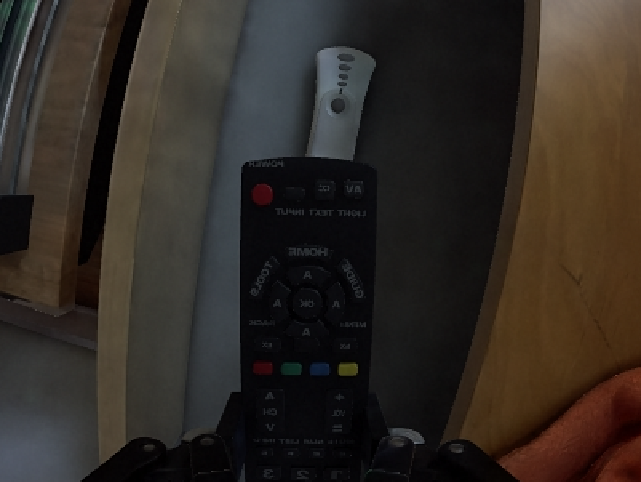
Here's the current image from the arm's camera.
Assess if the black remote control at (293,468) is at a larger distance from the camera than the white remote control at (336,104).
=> no
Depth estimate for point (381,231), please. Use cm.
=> 44.1 cm
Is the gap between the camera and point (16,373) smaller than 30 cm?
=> no
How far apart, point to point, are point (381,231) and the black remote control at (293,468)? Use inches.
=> 12.4 in
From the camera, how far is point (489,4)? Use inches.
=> 16.3 in
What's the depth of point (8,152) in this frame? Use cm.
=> 21.0 cm
